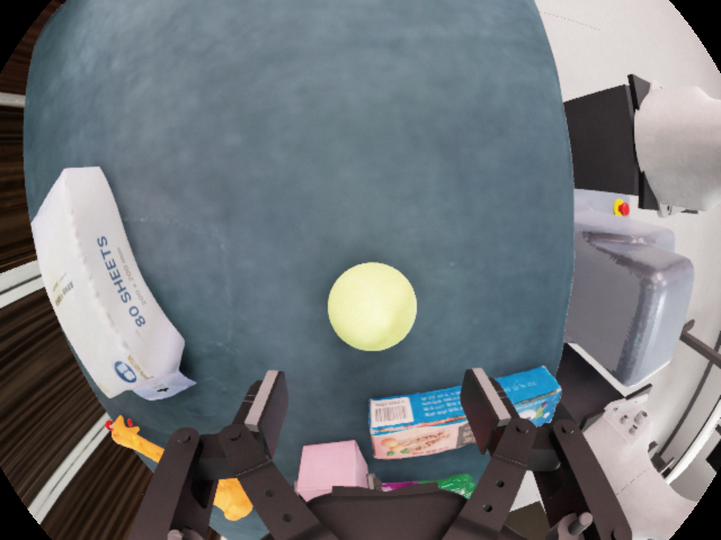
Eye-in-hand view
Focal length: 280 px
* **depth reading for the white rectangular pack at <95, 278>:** 0.172 meters
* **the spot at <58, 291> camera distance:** 0.164 meters
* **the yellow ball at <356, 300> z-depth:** 0.183 meters
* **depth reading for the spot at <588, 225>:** 0.436 meters
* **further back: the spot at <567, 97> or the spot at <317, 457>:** The spot at <567, 97>
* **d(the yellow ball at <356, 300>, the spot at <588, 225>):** 0.538 meters
